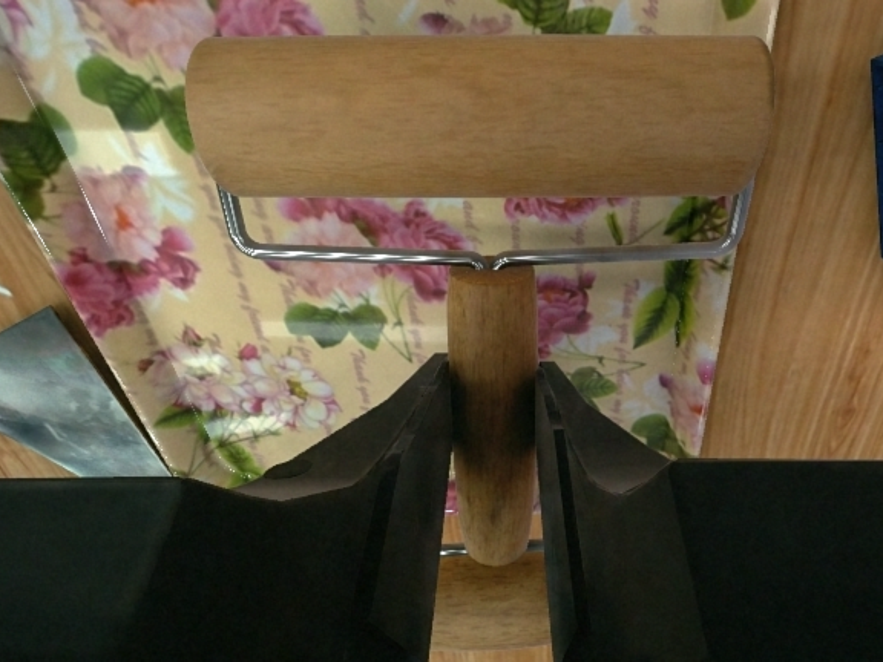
is the scraper at column 11, row 373 left of the jaws

yep

Camera distance of the scraper at column 11, row 373? Give it in m.

0.212 m

